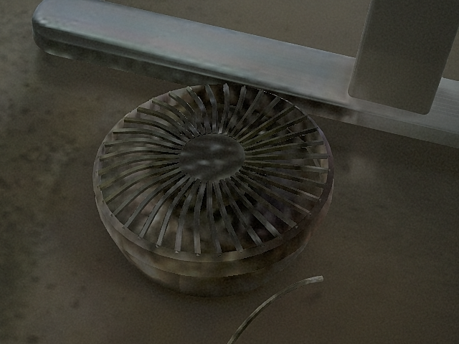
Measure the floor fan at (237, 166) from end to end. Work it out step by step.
True size ≈ 20.8 cm
Opposite edges: (122, 253), (307, 115)
Apparent size = √((307 − 122)² + (253 − 115)²) = 231 px
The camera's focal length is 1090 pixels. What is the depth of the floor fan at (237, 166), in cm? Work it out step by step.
Distance = focal length × true size / apparent size = 1090 × 20.8 / 231 = 98.1 cm
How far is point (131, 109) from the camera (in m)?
1.079
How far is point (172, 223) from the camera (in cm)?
92.3
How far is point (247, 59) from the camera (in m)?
1.059
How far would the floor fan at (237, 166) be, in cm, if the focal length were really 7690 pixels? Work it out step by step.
Distance = focal length × true size / apparent size = 7690 × 20.8 / 231 = 692.4 cm
